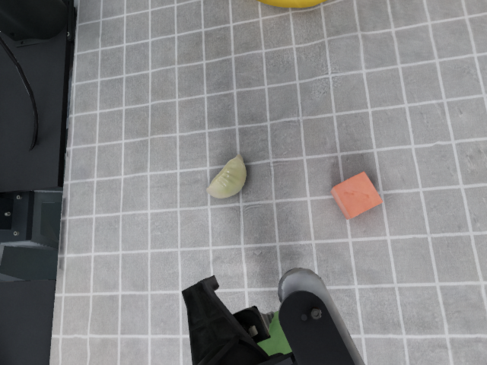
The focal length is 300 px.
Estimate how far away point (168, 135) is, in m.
0.384
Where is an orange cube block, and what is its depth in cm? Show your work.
Position in the image: (358, 199)
Edge pixels: (337, 204), (374, 186)
Span in pixels = √((374 - 337)² + (204 - 186)²) = 41 px
True span ≈ 4.3 cm
Depth = focal length · true span / span in pixels = 300 · 4.3 / 41 = 31.5 cm
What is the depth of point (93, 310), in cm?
36.3
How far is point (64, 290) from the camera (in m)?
0.375
